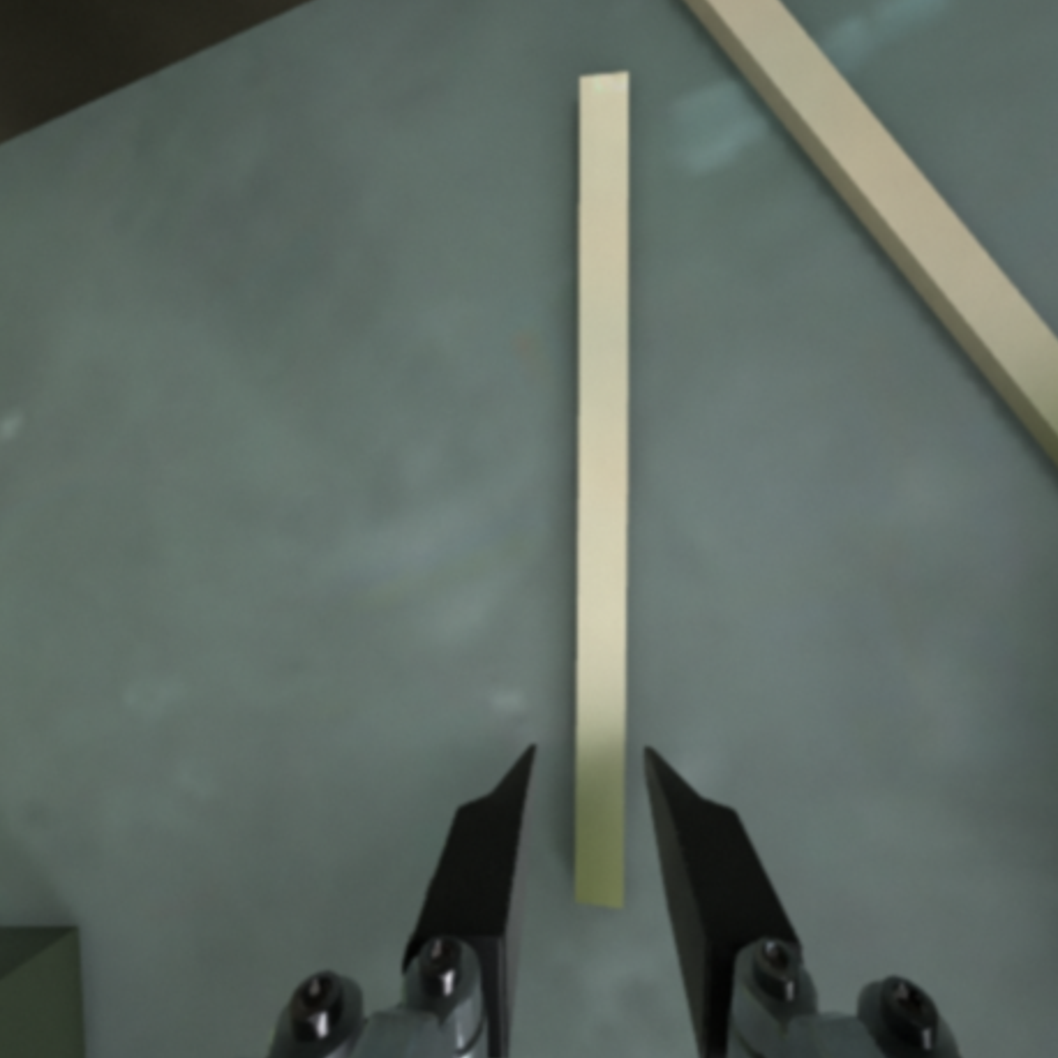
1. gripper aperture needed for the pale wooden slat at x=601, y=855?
14mm
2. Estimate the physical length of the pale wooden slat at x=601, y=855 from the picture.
247mm
